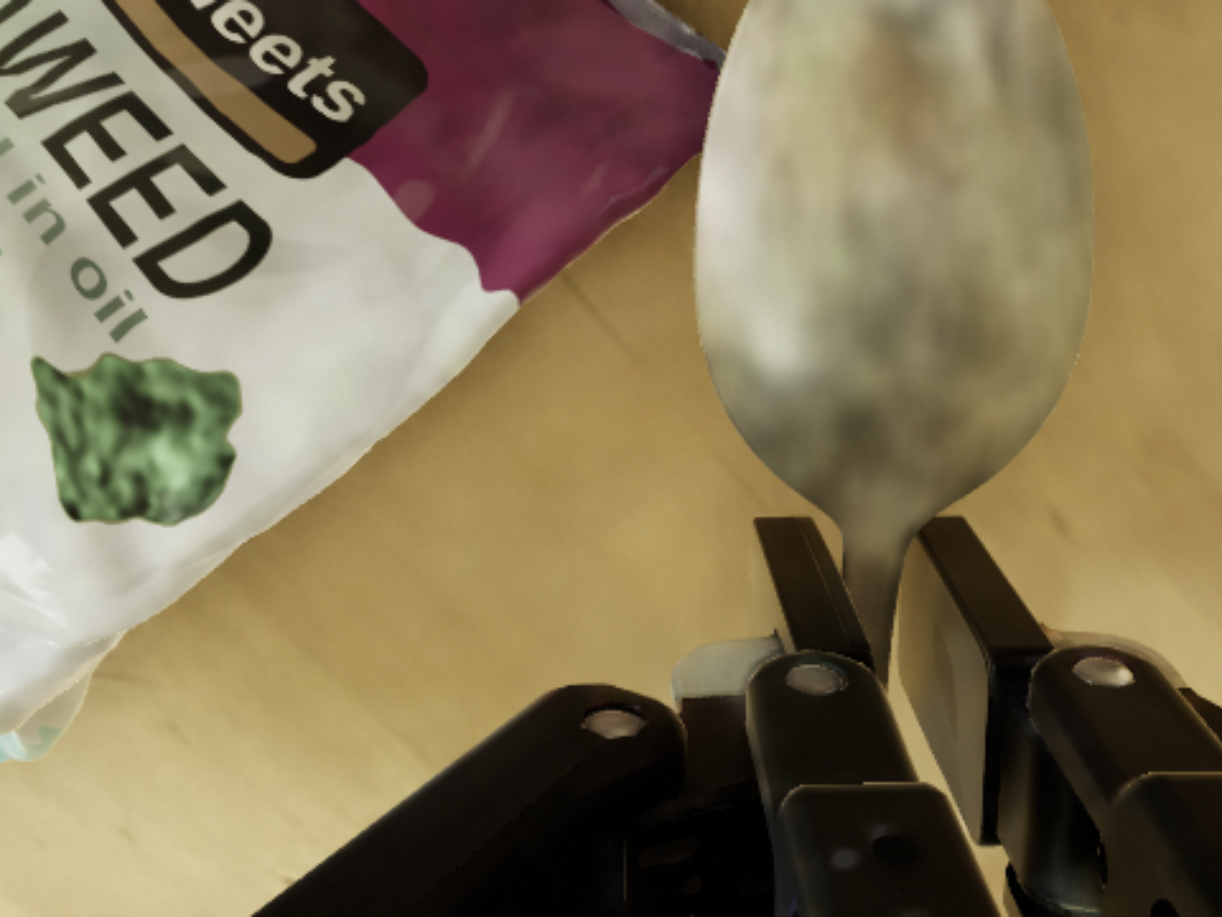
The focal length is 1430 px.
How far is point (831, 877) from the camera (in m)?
0.092
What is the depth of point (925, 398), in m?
0.145
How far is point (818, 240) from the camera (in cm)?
14.3
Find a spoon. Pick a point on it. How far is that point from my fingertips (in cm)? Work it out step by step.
Where the fingertips would meet: pixel (855, 590), depth ≈ 17.0 cm
Spoon: pixel (935, 171), depth ≈ 14.2 cm
Ahead = object depth - fingertip depth = 14.2 - 17.0 = -2.8 cm
Right of the fingertips ≈ 0.3 cm
Down from the fingertips ≈ -4.4 cm
Straight-line distance = sqrt(ahead^2 + right^2 + down^2) = sqrt((-2.8)^2 + 0.3^2 + (-4.4)^2) = 5.2 cm
